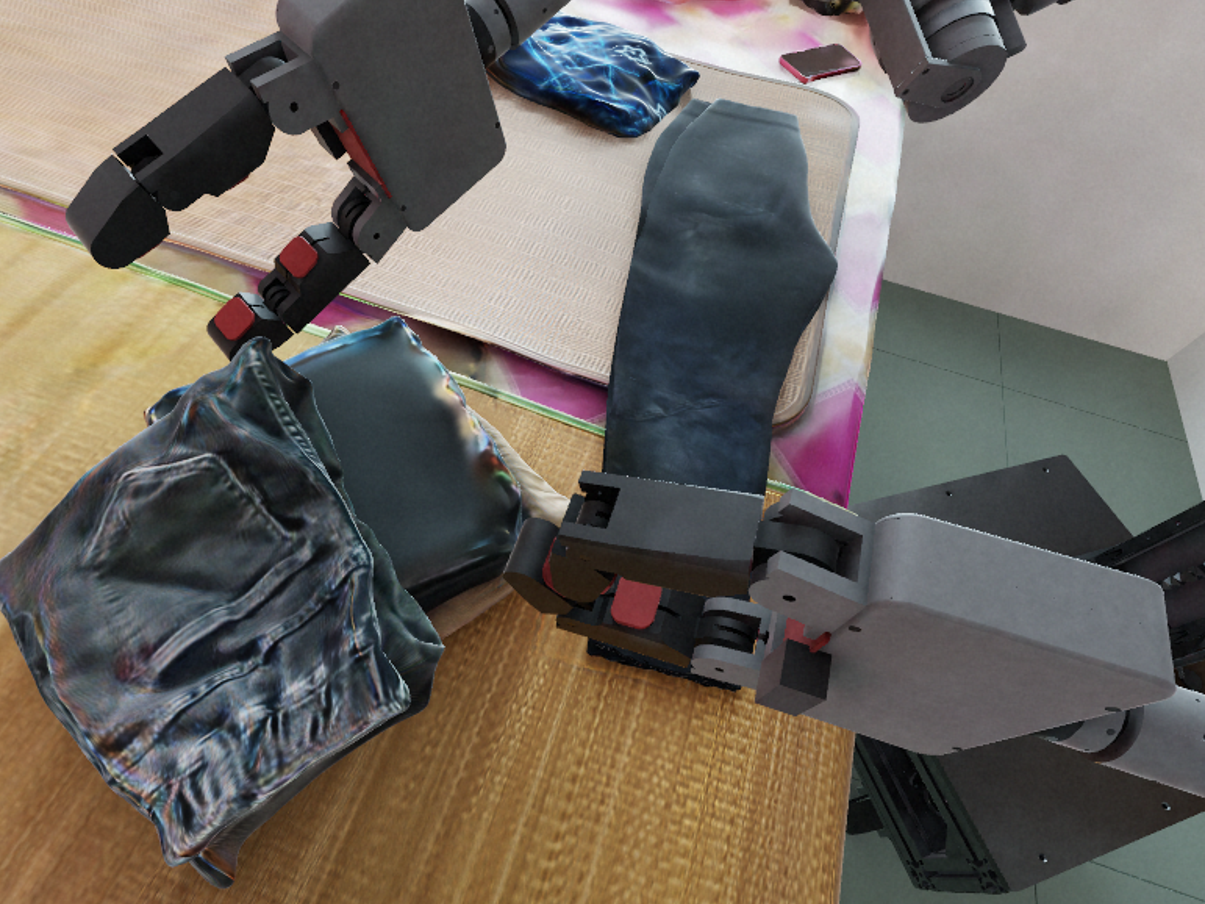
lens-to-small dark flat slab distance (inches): 43.9
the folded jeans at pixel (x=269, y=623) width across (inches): 9.8
